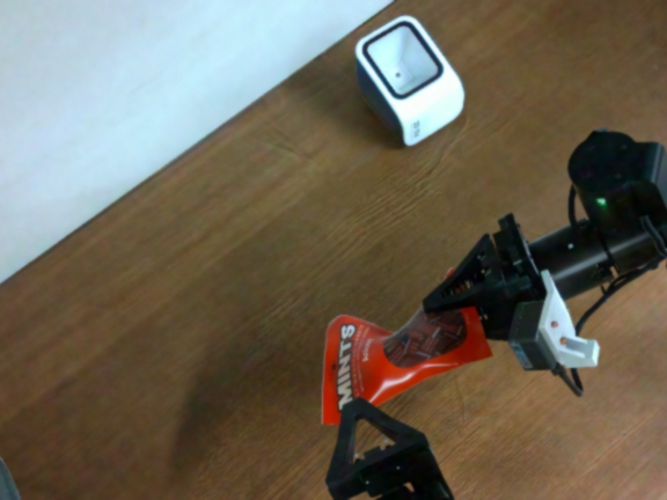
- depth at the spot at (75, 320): 105 centimetres
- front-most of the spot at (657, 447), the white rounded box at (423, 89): the spot at (657, 447)
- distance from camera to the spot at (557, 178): 109 centimetres
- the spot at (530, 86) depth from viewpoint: 116 centimetres
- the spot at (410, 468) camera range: 57 centimetres
